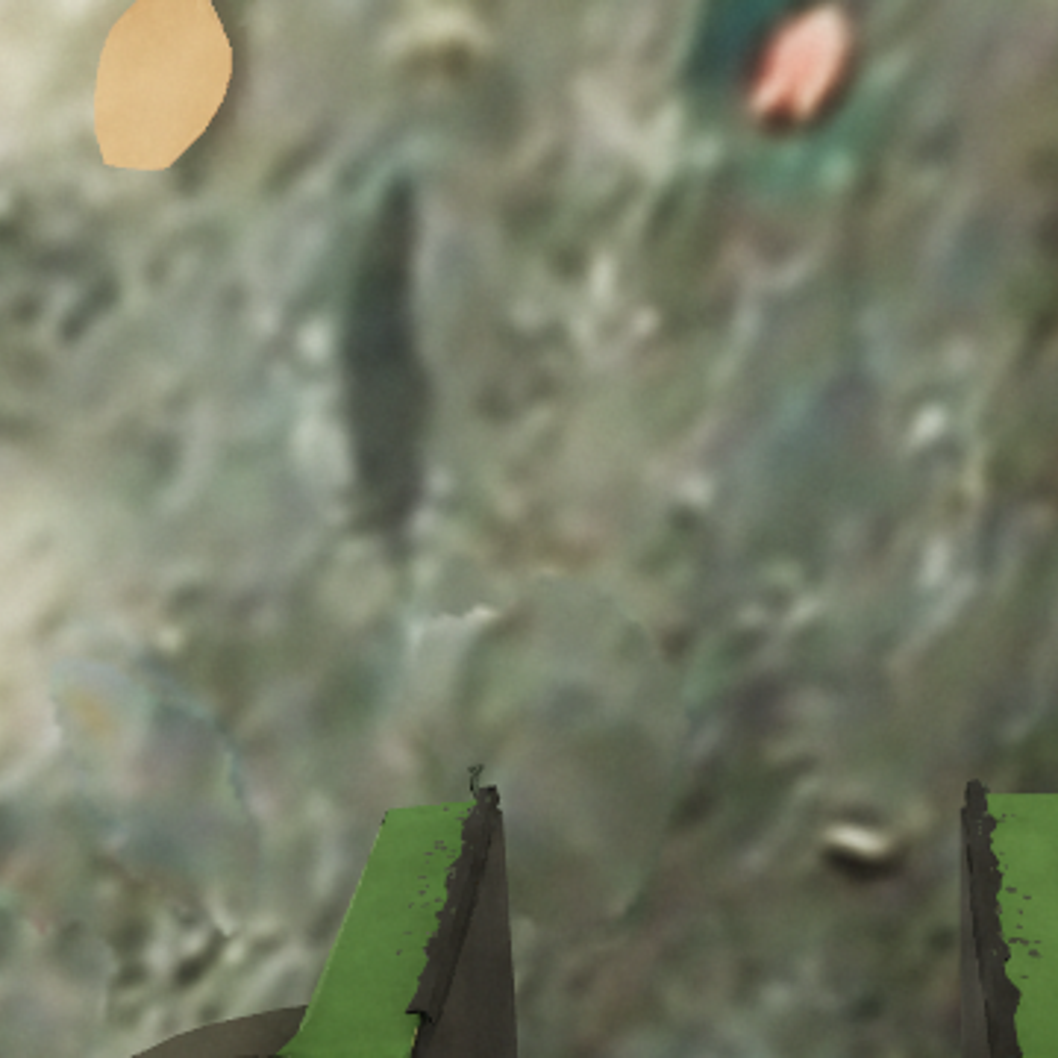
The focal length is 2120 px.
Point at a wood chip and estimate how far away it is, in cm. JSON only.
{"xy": [151, 92], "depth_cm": 19.2}
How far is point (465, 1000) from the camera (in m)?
0.13
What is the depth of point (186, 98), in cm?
19.2
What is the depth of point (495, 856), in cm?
14.5
